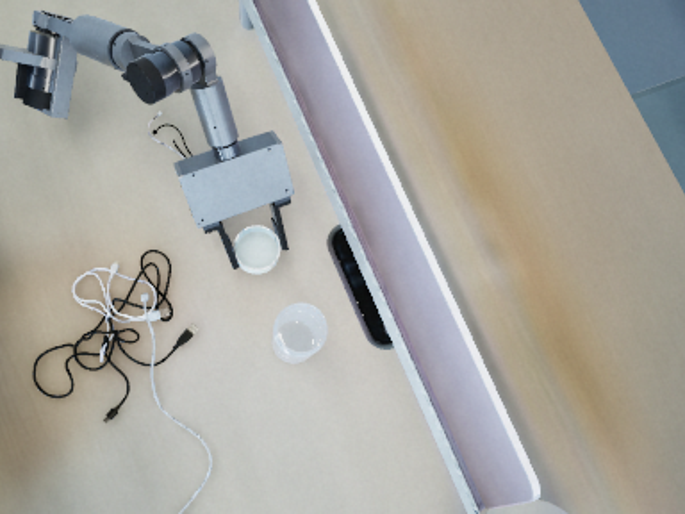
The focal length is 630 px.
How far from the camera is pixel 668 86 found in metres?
1.50

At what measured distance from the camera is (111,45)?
2.533 feet

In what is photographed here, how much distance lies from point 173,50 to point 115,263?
373 mm

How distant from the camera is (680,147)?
1466 millimetres

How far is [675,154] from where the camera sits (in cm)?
146.0

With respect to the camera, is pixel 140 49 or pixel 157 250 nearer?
pixel 140 49

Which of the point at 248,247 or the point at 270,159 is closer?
the point at 270,159

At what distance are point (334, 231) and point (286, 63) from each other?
0.875 feet

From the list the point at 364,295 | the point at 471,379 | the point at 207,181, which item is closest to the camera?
the point at 471,379

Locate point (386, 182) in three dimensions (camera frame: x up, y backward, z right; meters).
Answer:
(0.084, -0.720, 0.050)

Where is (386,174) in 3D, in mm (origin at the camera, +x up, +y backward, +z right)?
(93, -710, 49)

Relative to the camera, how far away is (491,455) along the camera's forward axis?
0.72 m

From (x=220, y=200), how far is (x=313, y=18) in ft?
0.86

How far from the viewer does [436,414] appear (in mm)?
827

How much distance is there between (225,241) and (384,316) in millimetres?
249

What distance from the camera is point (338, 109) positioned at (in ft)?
2.58

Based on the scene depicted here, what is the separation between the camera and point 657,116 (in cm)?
147.9

